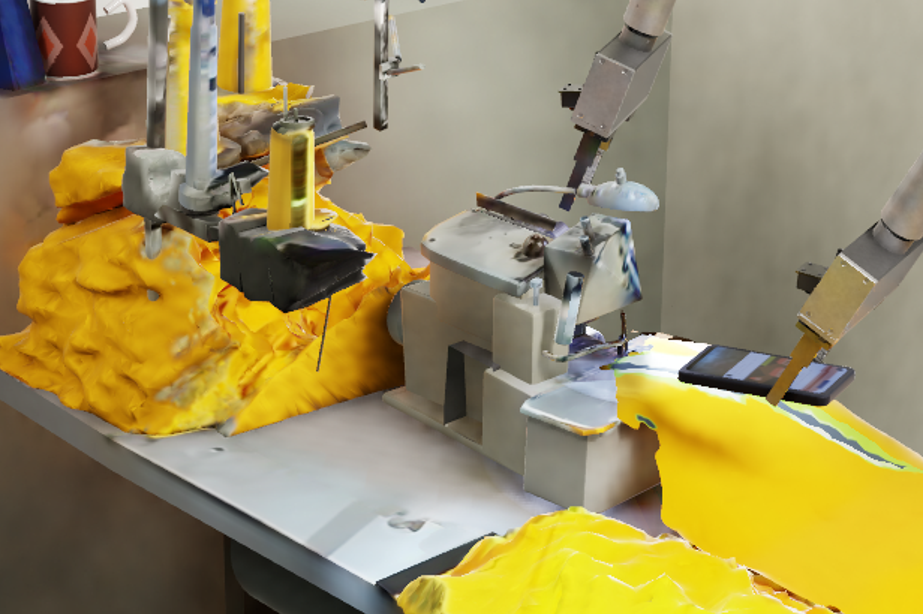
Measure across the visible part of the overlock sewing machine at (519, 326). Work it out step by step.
Physical span ≈ 25.4 cm
Edges: (458, 441), (573, 226)
Apparent span = √((573 - 458)² + (441 - 226)²) = 244 px
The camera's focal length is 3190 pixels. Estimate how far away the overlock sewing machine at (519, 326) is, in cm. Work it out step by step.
Distance = focal length × physical span / apparent span = 3190 × 25.4 / 244 = 332.1 cm
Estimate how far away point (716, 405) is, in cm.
312.2
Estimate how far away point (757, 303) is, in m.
4.394
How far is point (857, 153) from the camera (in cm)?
442.2
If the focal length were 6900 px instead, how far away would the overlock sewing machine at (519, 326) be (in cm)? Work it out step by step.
Distance = focal length × physical span / apparent span = 6900 × 25.4 / 244 = 718.3 cm
